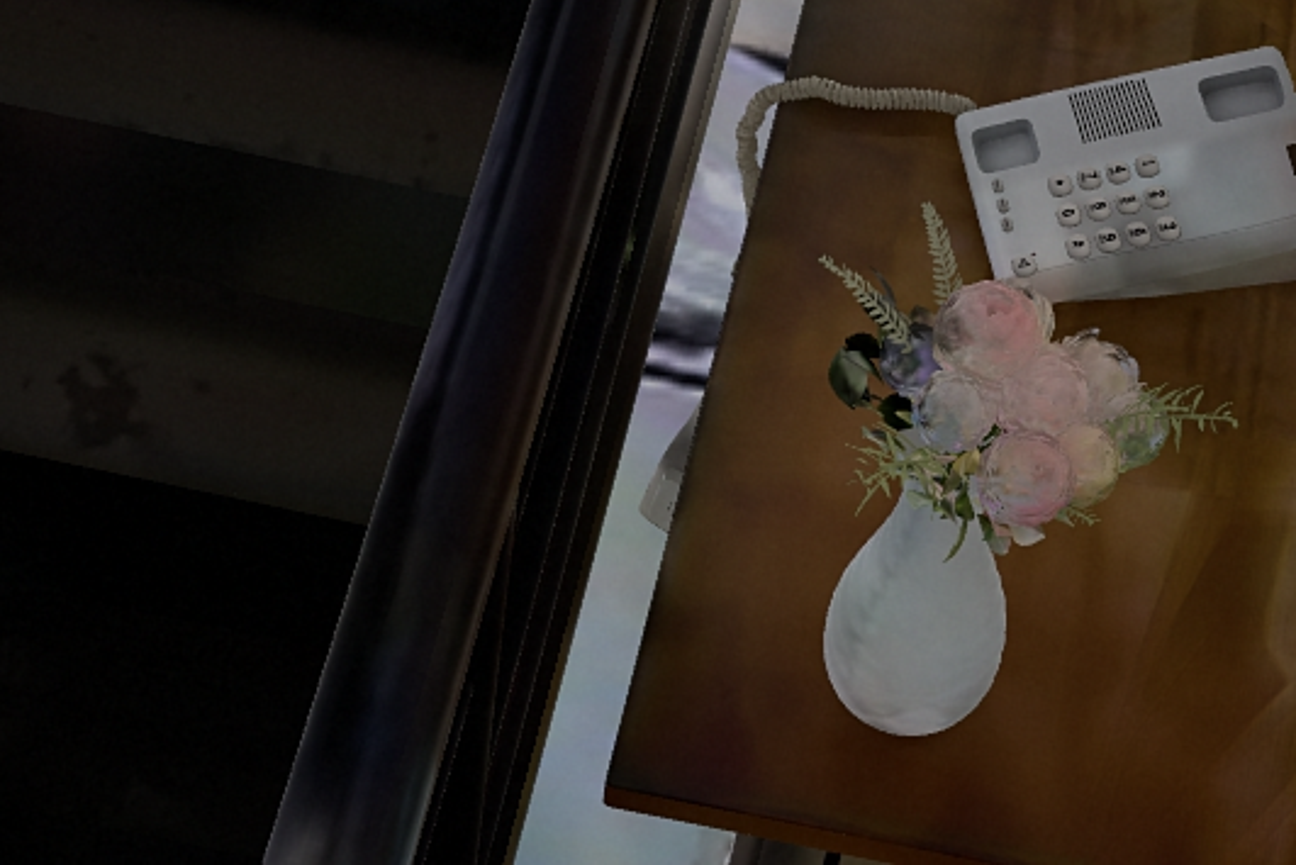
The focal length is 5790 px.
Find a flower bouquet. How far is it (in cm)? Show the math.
Pixel: (948, 366)
Edge pixels: (913, 508), (1052, 307)
Size in the image = √((1052 - 913)² + (508 - 307)²) = 244 px
Physical size ≈ 14.2 cm
Distance from the camera = focal length · physical size / size in the image = 5790 · 14.2 / 244 = 337.0 cm
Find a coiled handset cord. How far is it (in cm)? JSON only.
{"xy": [758, 115], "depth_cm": 373.8}
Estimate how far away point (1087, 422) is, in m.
3.15
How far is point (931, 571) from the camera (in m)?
3.27
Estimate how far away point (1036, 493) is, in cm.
310.8
